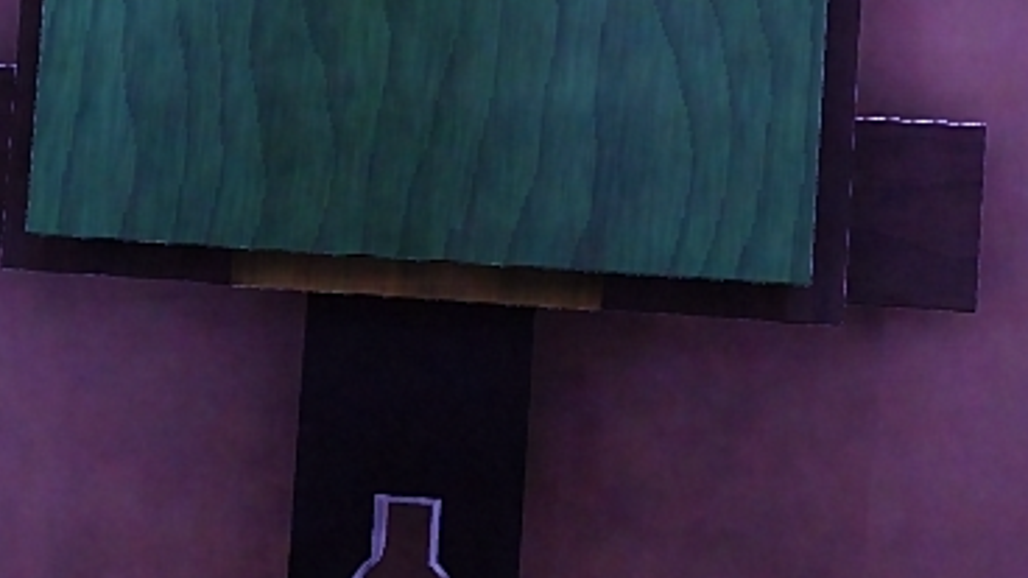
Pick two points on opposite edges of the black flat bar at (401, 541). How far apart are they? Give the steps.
Physical size ≈ 2.6 cm
Edges: (290, 535), (519, 549)
Size in pixels = √((519 - 290)² + (549 - 535)²) = 229 px
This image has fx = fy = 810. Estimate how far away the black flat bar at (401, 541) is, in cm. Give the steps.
Distance = focal length × physical size / size in pixels = 810 × 2.6 / 229 = 9.2 cm
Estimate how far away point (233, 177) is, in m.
0.081
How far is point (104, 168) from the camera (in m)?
0.081
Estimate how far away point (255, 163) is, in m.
0.081
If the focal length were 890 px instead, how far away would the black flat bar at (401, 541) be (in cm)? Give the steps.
Distance = focal length × physical size / size in pixels = 890 × 2.6 / 229 = 10.1 cm
